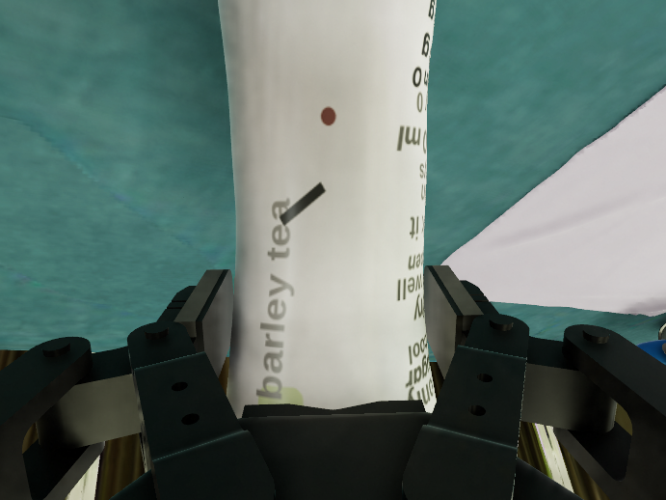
The 3D distance between pixel (414, 162) and pixel (498, 318) comes to 0.041 m.
The distance between the camera and pixel (414, 162) comes out to 0.119 m.
Between pixel (215, 352) and pixel (525, 265), the one that lies farther from the camera is pixel (525, 265).
Pixel (242, 308) has a depth from the camera of 0.126 m.
The z-distance from the camera to pixel (498, 318) is 0.109 m.
Pixel (246, 259) is at a depth of 0.124 m.
The camera is separated from pixel (282, 305) by 0.118 m.
The vector from pixel (525, 265) to pixel (242, 308) has a length of 0.374 m.
